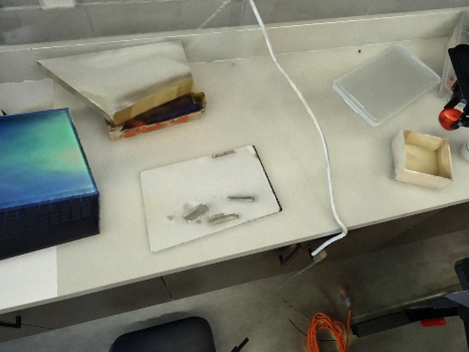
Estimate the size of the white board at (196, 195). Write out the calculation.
Real size ≈ 31.7 cm
Opposite edges: (145, 212), (267, 174)
Size in pixels = √((267 - 145)² + (212 - 174)²) = 128 px
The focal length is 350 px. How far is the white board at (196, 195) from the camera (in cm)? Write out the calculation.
Distance from the camera = focal length × real size / size in pixels = 350 × 31.7 / 128 = 86.7 cm
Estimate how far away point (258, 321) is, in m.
1.552
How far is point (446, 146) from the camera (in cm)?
96.1
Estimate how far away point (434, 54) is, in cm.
121.0
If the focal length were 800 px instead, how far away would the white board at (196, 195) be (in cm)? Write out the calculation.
Distance from the camera = focal length × real size / size in pixels = 800 × 31.7 / 128 = 198.1 cm
